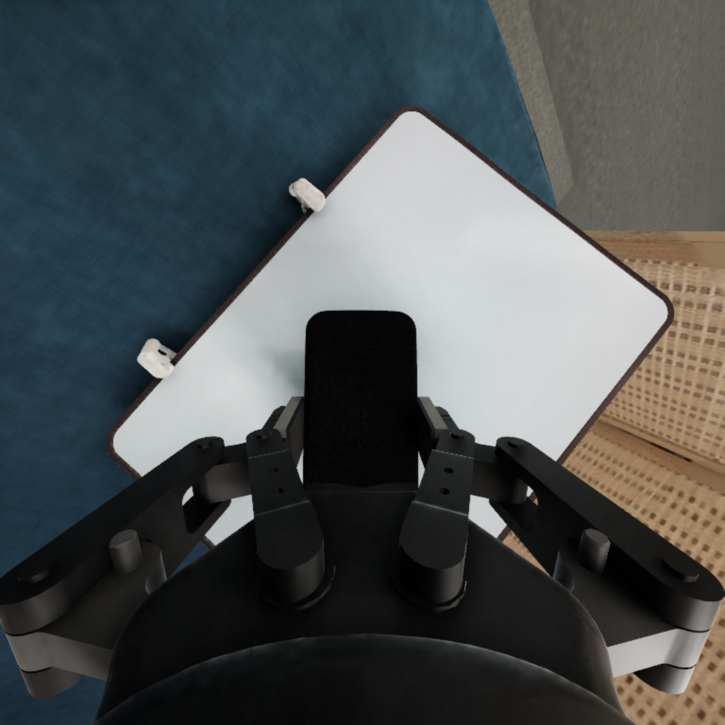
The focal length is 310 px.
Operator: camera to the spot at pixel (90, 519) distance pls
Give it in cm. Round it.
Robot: approx. 7 cm
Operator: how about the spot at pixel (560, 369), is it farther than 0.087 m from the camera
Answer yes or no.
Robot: yes
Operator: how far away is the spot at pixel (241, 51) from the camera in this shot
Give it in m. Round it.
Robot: approx. 0.18 m
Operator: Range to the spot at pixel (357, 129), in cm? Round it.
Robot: approx. 23 cm
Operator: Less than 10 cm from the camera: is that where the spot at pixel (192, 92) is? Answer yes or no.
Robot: no
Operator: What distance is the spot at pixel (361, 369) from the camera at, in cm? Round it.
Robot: approx. 14 cm
